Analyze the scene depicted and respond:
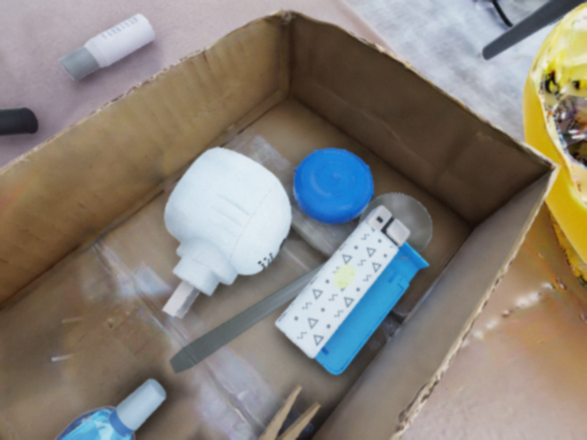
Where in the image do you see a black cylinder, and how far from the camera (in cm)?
(16, 117), 21.1 cm

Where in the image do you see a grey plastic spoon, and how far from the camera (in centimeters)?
(260, 311), 17.0 centimeters

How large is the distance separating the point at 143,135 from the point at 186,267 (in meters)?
0.08

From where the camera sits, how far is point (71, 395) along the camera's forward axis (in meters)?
0.16

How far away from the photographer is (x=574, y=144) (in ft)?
0.62

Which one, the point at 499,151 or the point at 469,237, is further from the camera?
the point at 469,237

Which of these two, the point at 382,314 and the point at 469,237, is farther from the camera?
the point at 469,237

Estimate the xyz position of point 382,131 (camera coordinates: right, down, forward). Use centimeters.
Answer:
(5.6, -5.6, 20.3)

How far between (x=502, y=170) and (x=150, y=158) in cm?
19.2

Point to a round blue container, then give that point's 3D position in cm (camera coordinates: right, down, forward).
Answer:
[323, 191], at (1.8, -1.7, 19.2)

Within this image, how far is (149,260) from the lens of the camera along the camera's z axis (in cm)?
18.6

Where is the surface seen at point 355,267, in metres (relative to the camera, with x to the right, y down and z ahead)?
(0.031, 0.023, 0.160)

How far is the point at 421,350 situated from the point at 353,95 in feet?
0.49

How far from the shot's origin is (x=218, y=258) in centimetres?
15.0

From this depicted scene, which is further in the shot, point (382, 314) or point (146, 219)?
point (146, 219)

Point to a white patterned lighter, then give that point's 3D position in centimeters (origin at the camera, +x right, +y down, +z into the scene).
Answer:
(355, 259), at (3.1, 2.0, 16.1)

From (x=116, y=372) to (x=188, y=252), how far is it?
7.4cm

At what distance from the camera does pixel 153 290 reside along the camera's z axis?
179mm

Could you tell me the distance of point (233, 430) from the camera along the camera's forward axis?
152mm

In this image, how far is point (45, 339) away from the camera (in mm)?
167

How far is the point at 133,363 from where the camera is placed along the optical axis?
16.3 cm
